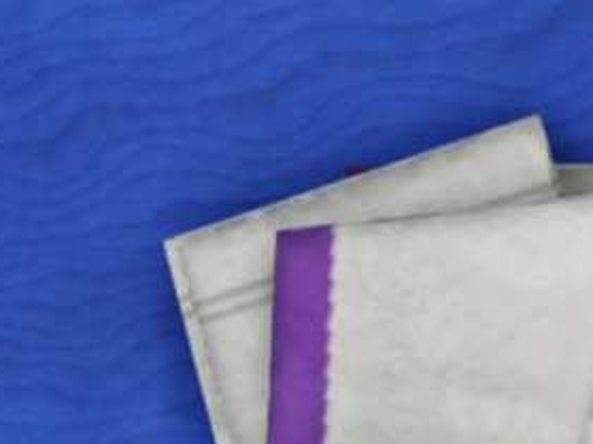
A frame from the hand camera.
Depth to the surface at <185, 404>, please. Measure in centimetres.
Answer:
25 cm.
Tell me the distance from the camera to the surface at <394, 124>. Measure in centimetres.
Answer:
23 cm.
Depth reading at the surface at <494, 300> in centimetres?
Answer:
19 cm.
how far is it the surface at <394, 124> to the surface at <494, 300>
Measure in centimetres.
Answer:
5 cm.
